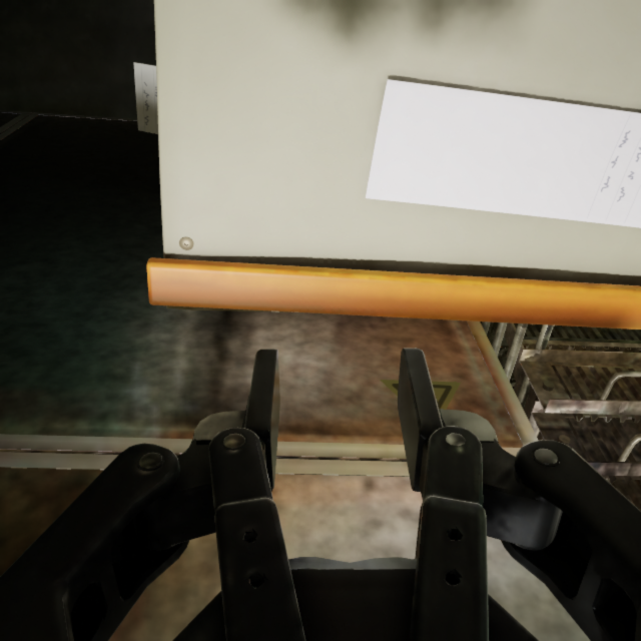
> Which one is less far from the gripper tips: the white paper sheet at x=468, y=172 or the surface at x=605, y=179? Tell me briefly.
closer: the white paper sheet
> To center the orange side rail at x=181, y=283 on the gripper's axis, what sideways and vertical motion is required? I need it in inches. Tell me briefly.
Shift 3.7 inches to the left and 2.7 inches down.
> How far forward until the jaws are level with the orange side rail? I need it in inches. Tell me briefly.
About 7.5 inches.
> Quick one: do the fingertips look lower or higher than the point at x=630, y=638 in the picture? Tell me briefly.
In the picture, the fingertips appear higher than the point at x=630, y=638.
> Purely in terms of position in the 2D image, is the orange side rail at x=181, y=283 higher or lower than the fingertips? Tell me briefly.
The orange side rail at x=181, y=283 is higher in the 2D image.
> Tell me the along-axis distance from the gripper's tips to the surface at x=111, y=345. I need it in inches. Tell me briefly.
9.4 inches more.
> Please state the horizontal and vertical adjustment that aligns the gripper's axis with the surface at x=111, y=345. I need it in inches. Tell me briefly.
Shift 6.5 inches to the left and 5.7 inches down.
